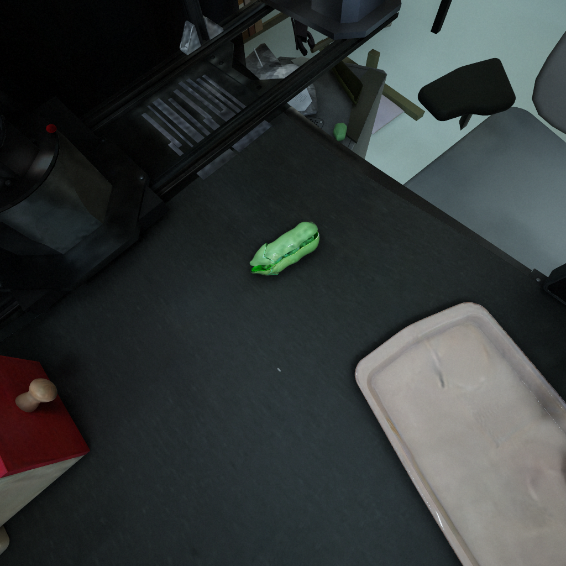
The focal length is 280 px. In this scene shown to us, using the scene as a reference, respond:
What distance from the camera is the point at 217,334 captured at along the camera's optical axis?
301 mm

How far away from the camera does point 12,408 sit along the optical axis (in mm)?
229

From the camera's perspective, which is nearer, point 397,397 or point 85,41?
point 397,397

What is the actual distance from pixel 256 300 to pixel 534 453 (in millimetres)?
287

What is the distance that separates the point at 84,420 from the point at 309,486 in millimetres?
231

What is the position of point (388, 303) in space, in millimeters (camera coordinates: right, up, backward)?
(114, -22, -299)

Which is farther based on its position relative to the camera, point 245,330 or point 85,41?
point 85,41

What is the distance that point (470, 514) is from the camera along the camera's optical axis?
231 millimetres

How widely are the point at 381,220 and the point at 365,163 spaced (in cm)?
8.9

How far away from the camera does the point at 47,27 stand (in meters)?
0.356

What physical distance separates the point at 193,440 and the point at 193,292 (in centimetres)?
15.1

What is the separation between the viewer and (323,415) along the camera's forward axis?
267 millimetres

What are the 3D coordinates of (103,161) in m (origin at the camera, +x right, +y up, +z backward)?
(-0.223, 0.152, -0.347)

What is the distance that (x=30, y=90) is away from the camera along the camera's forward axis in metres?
0.407

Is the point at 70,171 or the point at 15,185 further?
the point at 70,171

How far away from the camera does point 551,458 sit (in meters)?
0.239

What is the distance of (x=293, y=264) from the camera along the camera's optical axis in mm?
323
